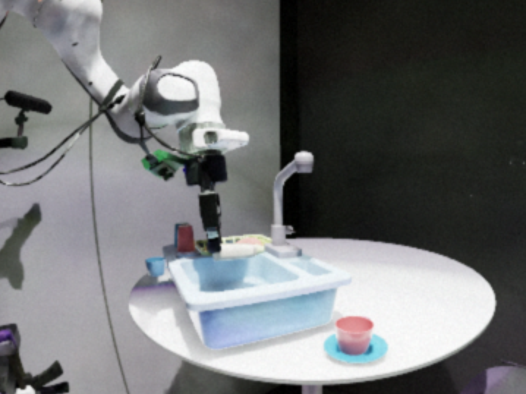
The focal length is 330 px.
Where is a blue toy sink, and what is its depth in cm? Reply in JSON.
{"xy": [198, 295], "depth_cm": 44.0}
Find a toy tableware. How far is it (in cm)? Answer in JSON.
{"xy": [355, 328], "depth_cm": 50.0}
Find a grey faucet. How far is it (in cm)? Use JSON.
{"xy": [277, 249], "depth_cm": 63.8}
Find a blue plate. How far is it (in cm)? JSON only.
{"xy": [331, 344], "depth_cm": 49.3}
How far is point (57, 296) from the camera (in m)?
1.014
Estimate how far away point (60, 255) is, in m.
1.015
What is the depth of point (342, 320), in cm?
49.4
